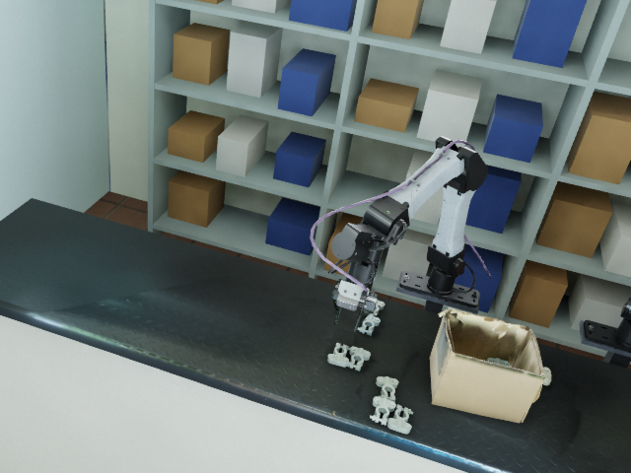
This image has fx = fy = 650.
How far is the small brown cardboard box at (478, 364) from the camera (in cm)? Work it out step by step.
True span ≈ 24.6 cm
Endpoints: (430, 353), (544, 379)
Span in pixels = √((544 - 430)² + (379 - 353)²) = 117 px
Depth = focal length · true span / span in pixels = 650 · 24.6 / 117 = 136.7 cm
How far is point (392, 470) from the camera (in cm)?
139.1
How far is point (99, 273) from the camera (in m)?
1.648
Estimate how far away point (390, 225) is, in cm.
131.7
